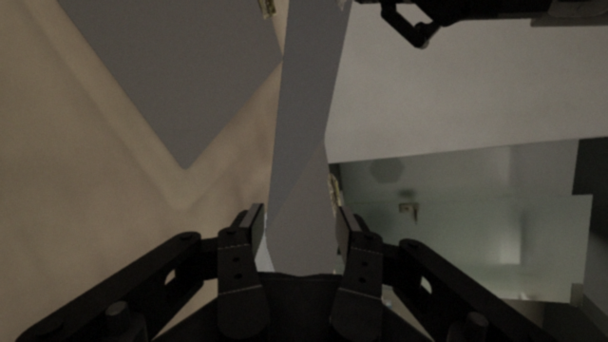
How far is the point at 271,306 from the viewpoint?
0.070 meters

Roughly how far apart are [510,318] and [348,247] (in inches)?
2.53

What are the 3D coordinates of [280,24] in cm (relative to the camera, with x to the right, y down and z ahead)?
(-4.2, -26.7, 42.8)

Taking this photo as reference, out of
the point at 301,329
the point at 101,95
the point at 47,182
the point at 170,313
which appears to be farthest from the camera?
the point at 101,95

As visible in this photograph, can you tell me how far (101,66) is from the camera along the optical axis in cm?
14.0

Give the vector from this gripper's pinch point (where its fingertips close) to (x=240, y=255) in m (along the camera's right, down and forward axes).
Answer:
(-0.020, -0.002, -0.068)

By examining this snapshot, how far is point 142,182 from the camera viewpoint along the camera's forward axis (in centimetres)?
15.7

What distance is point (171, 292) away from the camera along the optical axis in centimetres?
9.8

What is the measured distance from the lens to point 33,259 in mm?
107

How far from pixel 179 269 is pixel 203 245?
0.043 ft

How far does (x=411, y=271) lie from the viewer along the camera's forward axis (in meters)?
0.102

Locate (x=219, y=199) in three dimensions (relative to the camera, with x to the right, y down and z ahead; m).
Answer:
(-0.082, 0.027, 0.230)

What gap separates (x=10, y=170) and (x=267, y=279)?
123 millimetres

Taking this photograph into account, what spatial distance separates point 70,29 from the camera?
0.127 meters

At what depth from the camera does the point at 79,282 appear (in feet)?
0.399

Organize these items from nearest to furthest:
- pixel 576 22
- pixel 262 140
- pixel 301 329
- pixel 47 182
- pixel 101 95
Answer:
1. pixel 301 329
2. pixel 47 182
3. pixel 101 95
4. pixel 576 22
5. pixel 262 140

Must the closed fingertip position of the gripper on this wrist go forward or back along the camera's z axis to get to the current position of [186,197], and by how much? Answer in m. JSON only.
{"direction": "forward", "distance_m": 0.040}

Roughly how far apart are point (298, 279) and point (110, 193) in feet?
0.422

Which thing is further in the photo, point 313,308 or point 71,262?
point 71,262

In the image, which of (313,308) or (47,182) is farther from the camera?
(47,182)

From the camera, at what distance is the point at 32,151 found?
10.9 cm

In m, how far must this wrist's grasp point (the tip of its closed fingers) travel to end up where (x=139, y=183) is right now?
0.109

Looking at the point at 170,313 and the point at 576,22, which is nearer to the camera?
the point at 170,313

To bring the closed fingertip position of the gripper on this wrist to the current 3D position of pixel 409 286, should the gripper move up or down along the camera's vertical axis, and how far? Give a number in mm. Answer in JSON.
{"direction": "down", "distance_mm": 18}

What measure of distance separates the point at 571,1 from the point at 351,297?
0.801 ft

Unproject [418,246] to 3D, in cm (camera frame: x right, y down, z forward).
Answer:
(5.0, 3.3, 10.2)
